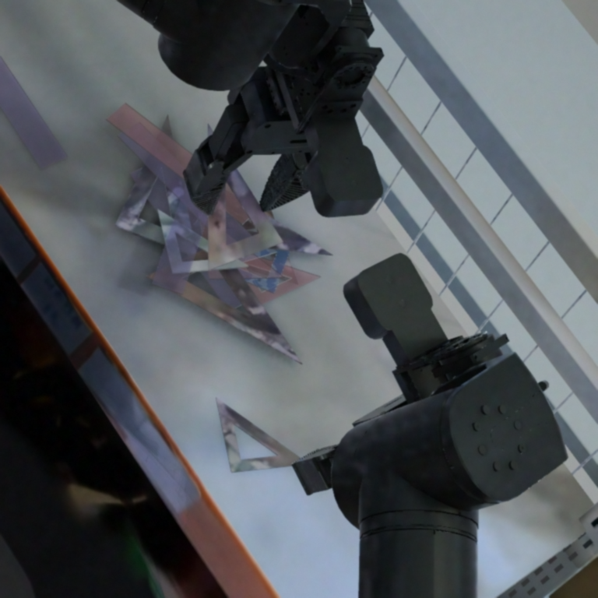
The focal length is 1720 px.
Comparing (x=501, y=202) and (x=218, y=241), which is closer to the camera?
(x=218, y=241)

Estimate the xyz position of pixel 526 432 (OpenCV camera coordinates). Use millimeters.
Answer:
(142, 83, 1073)

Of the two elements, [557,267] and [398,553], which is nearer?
[398,553]

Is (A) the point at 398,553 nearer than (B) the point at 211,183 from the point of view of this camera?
Yes

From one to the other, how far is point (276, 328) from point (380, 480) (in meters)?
0.44

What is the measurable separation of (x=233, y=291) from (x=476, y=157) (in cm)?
30.7

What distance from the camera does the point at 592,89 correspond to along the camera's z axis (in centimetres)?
174.3

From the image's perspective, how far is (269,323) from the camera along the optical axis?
1.50 m

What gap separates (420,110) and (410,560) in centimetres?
71.3

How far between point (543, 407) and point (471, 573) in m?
0.11

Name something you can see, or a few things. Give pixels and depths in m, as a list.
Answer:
- pink straight ruler [124,117]: 1.568 m

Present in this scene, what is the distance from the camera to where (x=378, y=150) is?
1637 millimetres

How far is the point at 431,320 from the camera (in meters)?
1.22

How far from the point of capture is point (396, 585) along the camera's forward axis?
104.5 cm

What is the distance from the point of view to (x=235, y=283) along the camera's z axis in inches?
59.50

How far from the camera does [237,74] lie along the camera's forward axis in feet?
4.14

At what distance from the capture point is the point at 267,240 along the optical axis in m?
1.50

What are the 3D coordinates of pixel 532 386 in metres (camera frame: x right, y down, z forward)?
(0.148, 0.055, 1.089)
